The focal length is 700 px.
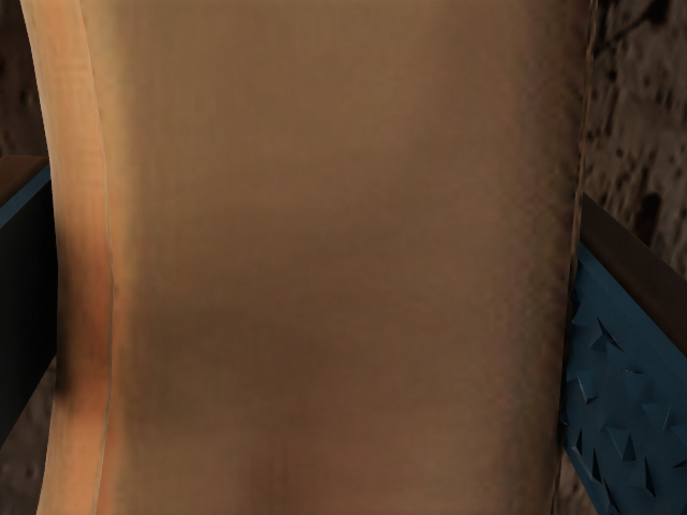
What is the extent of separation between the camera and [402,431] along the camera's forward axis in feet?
0.23

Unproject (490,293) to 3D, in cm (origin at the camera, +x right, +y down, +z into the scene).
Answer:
(1.4, 0.3, 6.8)

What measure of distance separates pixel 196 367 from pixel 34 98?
0.640ft

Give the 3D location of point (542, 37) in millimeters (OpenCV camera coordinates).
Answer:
(18, -20, 64)

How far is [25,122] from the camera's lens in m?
0.23

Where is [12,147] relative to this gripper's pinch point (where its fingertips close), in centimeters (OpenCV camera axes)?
(-10.2, -3.3, 13.8)

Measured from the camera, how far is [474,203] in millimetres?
66

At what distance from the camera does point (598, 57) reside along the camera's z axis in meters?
0.24

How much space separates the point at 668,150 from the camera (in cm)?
25.0

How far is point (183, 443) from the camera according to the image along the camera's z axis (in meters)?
0.07

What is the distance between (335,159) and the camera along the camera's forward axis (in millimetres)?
65

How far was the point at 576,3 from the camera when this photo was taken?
6.4 centimetres

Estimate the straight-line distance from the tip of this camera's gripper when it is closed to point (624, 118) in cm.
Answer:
19.0

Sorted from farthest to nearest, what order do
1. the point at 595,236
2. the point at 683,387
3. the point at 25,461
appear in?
the point at 25,461 → the point at 595,236 → the point at 683,387

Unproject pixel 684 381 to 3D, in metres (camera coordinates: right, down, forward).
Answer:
(0.024, 0.009, 0.051)

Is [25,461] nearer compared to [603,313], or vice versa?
[603,313]

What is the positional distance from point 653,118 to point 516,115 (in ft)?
0.68

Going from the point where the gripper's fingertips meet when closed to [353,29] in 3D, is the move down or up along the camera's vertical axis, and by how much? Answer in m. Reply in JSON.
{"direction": "up", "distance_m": 0.018}

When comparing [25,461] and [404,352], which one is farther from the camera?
[25,461]

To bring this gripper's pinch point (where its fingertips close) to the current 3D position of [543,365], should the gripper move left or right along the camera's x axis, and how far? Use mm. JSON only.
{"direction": "right", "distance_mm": 27}

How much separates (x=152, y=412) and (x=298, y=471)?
0.01m

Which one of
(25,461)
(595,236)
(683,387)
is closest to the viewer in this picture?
(683,387)

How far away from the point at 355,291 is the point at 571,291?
21mm

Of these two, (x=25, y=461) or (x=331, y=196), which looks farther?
(x=25, y=461)

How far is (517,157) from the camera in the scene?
0.07m

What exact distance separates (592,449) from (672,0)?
0.733 feet
